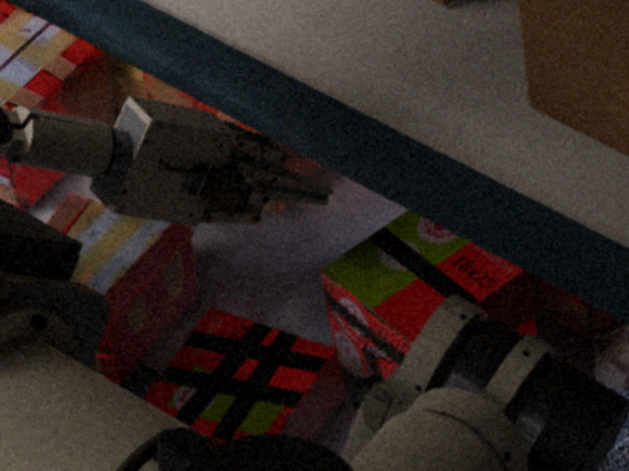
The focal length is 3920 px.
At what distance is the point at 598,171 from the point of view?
2566mm

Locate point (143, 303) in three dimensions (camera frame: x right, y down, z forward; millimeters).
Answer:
(-137, 55, 3148)

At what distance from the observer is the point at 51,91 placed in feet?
10.748

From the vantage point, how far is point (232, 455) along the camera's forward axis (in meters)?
2.284

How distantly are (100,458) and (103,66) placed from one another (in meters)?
1.047

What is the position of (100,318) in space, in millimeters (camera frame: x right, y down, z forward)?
(-136, 53, 2484)

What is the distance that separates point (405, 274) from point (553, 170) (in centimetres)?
49.3

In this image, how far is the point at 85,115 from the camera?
3.330 meters

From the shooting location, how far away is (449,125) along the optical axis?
2614 mm

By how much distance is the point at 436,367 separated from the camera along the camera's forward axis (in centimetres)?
252.5

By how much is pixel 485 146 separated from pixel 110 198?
0.457 metres

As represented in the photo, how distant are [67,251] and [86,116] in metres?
0.845

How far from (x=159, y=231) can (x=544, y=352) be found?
674 mm

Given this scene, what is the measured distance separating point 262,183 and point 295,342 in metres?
0.135

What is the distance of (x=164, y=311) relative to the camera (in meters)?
3.179

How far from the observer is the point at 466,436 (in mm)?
2452

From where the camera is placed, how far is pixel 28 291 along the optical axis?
2.413m

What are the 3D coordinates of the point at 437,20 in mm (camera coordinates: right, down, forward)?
(85, -148, 2688)
